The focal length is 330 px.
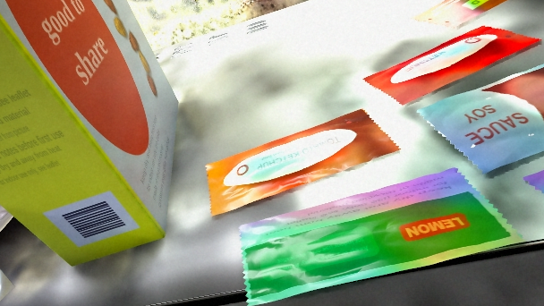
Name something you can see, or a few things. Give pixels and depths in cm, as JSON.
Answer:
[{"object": "colourful flat packet", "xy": [344, 249], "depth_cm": 11.6}, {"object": "sachet", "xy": [443, 63], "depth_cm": 18.2}]

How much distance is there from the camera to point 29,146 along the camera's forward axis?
104 millimetres

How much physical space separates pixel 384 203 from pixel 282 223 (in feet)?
0.13

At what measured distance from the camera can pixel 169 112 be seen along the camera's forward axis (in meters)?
0.21

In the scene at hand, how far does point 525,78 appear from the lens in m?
0.15

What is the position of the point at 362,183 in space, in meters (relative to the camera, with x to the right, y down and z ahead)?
(0.037, 0.013, 0.139)

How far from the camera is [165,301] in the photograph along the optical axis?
12.0 centimetres

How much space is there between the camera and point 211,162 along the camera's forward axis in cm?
17.7

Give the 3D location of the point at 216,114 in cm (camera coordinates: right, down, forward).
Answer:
(-3.7, -2.6, 21.5)

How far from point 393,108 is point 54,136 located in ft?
0.50

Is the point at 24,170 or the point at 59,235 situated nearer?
the point at 24,170

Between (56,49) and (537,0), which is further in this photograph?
(537,0)

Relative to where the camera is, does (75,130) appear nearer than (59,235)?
Yes

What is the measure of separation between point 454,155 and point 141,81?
0.16 meters

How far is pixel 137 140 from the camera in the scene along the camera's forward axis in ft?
0.48

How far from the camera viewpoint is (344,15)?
284mm

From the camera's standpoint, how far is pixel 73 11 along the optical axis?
12.3 cm

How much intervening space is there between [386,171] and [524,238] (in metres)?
0.05
